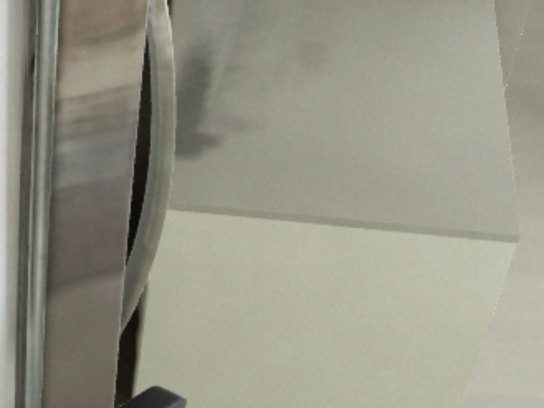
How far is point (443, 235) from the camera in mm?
2643

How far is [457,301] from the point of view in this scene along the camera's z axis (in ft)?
9.02

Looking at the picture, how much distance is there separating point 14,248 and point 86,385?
258mm

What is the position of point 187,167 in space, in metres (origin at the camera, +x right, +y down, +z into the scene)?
(-0.122, -0.053, 2.647)

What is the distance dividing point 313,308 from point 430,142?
0.30 m

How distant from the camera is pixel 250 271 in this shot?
270.6 centimetres

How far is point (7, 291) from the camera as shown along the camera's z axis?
6.614ft

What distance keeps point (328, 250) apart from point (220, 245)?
0.16 m

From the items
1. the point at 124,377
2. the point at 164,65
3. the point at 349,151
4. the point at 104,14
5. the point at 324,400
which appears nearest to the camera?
the point at 104,14

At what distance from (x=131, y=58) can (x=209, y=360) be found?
44.25 inches

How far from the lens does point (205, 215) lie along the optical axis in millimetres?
2619

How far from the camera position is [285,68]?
2.82m

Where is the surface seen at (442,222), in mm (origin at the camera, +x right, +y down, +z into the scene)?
(244, 26, 2639)

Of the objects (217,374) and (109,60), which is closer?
(109,60)

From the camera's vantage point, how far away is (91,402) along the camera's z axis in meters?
2.19

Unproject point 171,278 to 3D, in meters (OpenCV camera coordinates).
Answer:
(-0.150, 0.110, 2.719)

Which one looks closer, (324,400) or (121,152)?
(121,152)

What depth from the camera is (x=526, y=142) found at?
3.77 m

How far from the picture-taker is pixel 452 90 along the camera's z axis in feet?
9.31

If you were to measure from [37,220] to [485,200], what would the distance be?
0.95m

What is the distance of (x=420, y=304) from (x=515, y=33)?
619 millimetres

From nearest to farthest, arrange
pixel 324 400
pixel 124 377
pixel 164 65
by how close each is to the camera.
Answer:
pixel 164 65
pixel 324 400
pixel 124 377

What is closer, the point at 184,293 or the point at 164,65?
the point at 164,65
